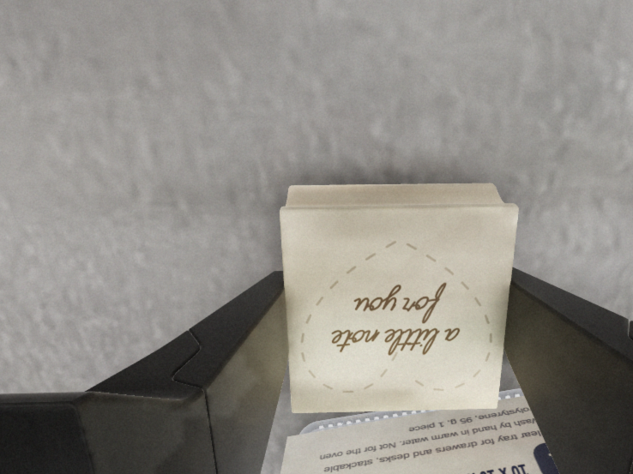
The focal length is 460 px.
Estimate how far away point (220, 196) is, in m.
0.135
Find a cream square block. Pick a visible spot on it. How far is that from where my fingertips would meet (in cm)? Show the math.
Where the fingertips would meet: pixel (383, 290), depth ≈ 11.2 cm
Cream square block: pixel (380, 337), depth ≈ 10.2 cm
Ahead = object depth − fingertip depth = 10.2 − 11.2 = -1.0 cm
Right of the fingertips ≈ -0.1 cm
Down from the fingertips ≈ 0.8 cm
Distance = √(ahead² + right² + down²) = √((-1.0)² + (-0.1)² + 0.8²) = 1.3 cm
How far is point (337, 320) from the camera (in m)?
0.100
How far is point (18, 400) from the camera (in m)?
0.036
